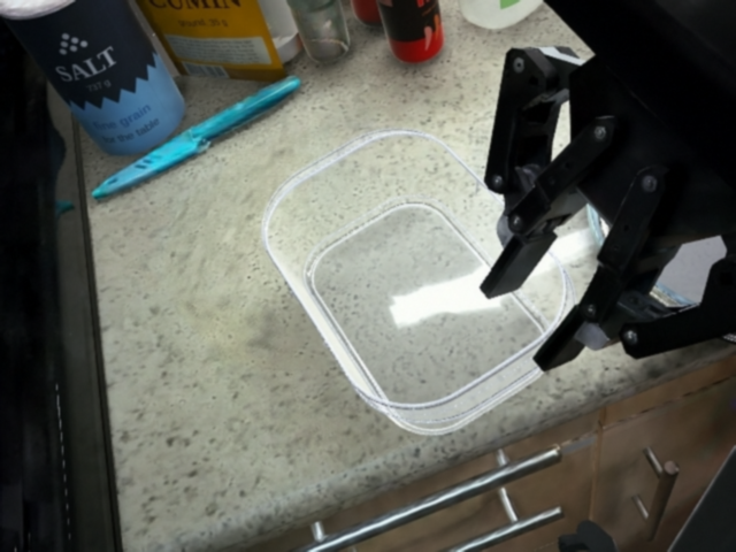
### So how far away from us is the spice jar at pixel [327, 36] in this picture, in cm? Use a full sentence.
The estimated depth of the spice jar at pixel [327, 36] from the camera is 58.6 centimetres.

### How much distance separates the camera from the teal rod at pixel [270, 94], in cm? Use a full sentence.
The teal rod at pixel [270, 94] sits 58.6 centimetres from the camera.

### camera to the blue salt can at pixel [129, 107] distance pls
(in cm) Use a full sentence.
Relative to the camera, the blue salt can at pixel [129, 107] sits at a depth of 56.6 centimetres.

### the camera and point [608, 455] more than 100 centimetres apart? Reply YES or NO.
NO

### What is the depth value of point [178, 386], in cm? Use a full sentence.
Along the camera's viewing axis, point [178, 386] is 46.5 centimetres out.

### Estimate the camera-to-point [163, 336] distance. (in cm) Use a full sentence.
In camera coordinates, point [163, 336] has a depth of 49.0 centimetres.

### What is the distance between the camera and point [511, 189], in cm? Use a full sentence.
The z-distance from the camera to point [511, 189] is 30.1 centimetres.

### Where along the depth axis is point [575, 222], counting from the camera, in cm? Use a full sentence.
Point [575, 222] has a depth from the camera of 46.9 centimetres.

